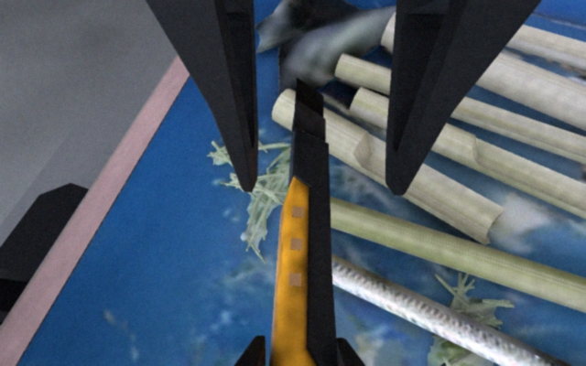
Please say if the pale green bamboo stalk seen at (555, 285) is on the left or right of the tool.
Answer:
right
What is the fingertip distance to the peeled stalk seen at (456, 199)? In cm, please. Digits only.
Answer:
17.9
How far must you still advance to be level with the pale green bamboo stalk seen at (555, 285)? In cm, please. Digits only.
Answer:
8.6
